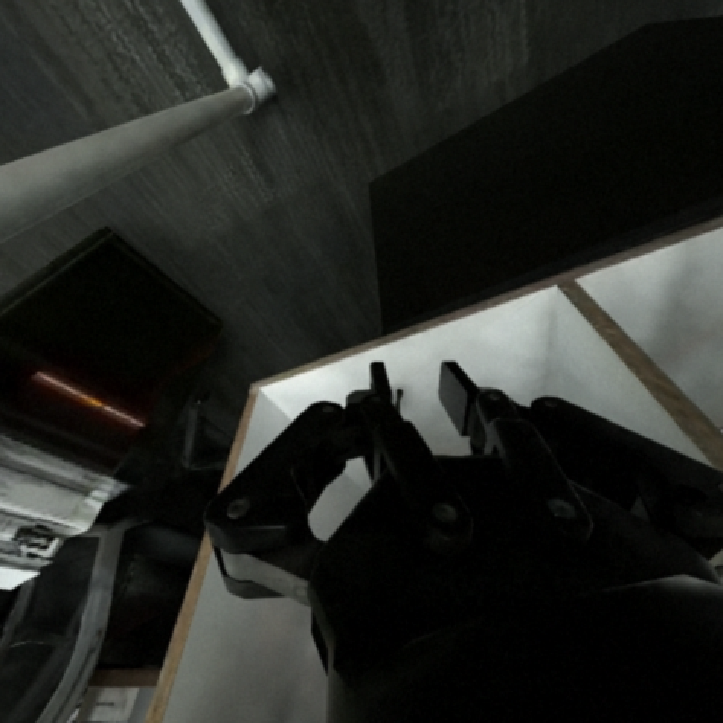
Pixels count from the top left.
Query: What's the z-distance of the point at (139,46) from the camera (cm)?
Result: 54.4
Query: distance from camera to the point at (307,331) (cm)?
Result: 97.0
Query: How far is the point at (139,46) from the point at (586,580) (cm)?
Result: 86.3
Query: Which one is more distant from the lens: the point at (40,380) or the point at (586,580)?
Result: point at (40,380)
